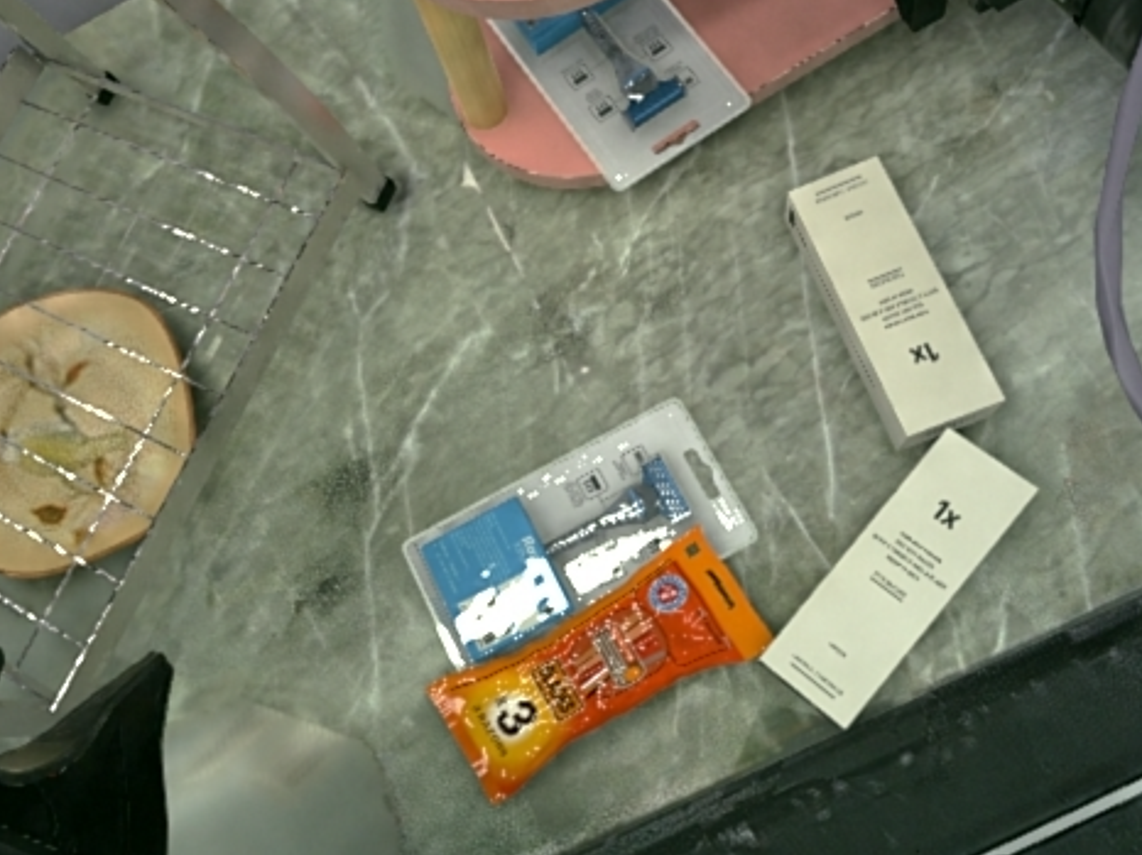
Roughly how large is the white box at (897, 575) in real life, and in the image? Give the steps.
Real size ≈ 16.6 cm
Endpoints: (799, 697), (994, 458)
Apparent size = √((994 − 799)² + (697 − 458)²) = 308 px
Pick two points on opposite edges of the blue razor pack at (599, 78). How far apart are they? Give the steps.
Real size ≈ 10.2 cm
Endpoints: (554, 112), (681, 17)
Apparent size = √((681 − 554)² + (112 − 17)²) = 159 px
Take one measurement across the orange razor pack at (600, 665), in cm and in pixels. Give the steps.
Real size ≈ 18.4 cm
Endpoints: (463, 747), (737, 584)
Apparent size = √((737 − 463)² + (747 − 584)²) = 319 px
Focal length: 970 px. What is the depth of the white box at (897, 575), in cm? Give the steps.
Distance from the camera = focal length × real size / apparent size = 970 × 16.6 / 308 = 52.3 cm
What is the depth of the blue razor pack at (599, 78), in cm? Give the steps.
Distance from the camera = focal length × real size / apparent size = 970 × 10.2 / 159 = 62.2 cm
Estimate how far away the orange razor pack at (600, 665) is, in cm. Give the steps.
Distance from the camera = focal length × real size / apparent size = 970 × 18.4 / 319 = 55.9 cm
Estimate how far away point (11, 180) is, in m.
0.74
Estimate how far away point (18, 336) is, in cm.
68.8
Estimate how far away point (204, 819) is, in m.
0.59
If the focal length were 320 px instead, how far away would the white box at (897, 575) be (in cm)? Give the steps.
Distance from the camera = focal length × real size / apparent size = 320 × 16.6 / 308 = 17.2 cm
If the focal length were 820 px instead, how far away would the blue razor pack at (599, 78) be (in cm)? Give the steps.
Distance from the camera = focal length × real size / apparent size = 820 × 10.2 / 159 = 52.6 cm
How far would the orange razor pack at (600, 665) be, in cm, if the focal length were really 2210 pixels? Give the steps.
Distance from the camera = focal length × real size / apparent size = 2210 × 18.4 / 319 = 127.5 cm
